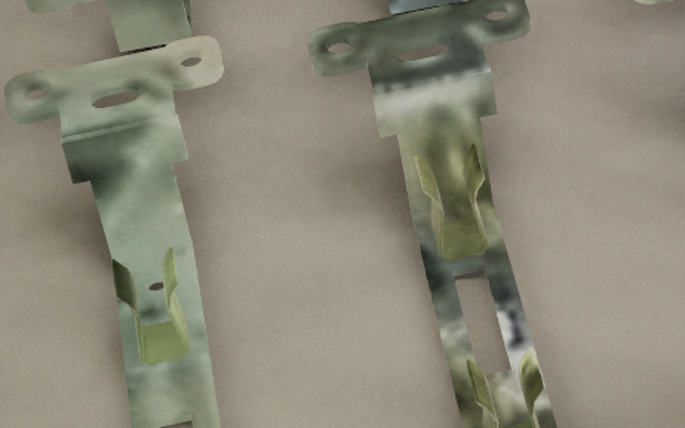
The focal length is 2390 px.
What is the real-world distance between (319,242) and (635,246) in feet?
0.144

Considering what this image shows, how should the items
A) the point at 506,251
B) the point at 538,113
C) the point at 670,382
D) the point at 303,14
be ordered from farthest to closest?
the point at 303,14
the point at 538,113
the point at 506,251
the point at 670,382

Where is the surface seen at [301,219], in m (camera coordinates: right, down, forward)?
(-0.006, 0.001, 0.338)

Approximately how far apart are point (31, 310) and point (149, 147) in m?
0.029

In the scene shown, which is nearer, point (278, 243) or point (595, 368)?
point (595, 368)

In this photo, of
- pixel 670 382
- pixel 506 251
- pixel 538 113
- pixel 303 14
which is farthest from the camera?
pixel 303 14

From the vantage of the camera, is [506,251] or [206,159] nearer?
[506,251]

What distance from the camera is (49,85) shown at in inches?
13.04

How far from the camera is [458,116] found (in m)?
0.323

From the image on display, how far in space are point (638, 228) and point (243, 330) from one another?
5.5 cm

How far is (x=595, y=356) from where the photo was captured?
0.310m

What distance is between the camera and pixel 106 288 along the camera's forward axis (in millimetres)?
334

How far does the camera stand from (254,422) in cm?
31.0

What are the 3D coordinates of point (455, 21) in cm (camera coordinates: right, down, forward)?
(1.6, -2.6, 32.8)

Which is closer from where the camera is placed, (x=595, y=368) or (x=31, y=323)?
(x=595, y=368)

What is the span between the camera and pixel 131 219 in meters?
0.331

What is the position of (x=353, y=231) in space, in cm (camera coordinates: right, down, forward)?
(0.2, 0.2, 33.5)

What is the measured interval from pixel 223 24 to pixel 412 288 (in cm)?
7.1

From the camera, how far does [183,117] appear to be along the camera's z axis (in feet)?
1.181

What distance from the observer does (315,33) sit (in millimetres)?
331

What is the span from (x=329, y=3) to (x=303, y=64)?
15mm

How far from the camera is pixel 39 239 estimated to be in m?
0.344

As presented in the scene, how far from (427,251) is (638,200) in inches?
1.19
